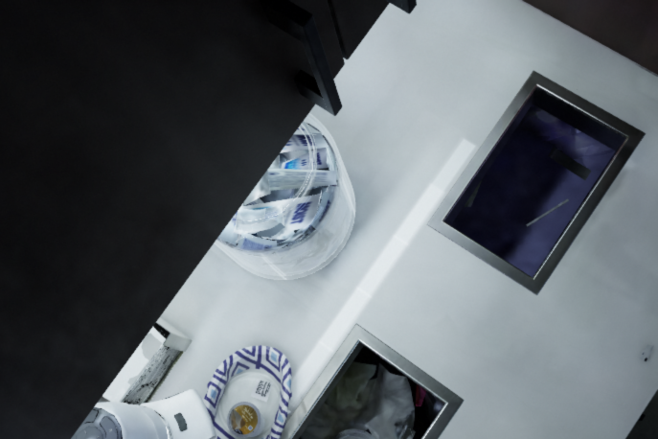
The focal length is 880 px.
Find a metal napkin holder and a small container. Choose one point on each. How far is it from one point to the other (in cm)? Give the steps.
Metal napkin holder: pixel (178, 339), depth: about 126.8 cm
Small container: pixel (244, 422), depth: about 128.5 cm
Offset across the image: about 15.4 cm
Depth offset = 128.5 - 126.8 = 1.7 cm
Distance = sqrt(offset across the image^2 + depth offset^2) = sqrt(15.4^2 + 1.7^2) = 15.5 cm
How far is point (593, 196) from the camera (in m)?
1.276
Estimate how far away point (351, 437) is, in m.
1.419
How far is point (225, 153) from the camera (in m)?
0.637
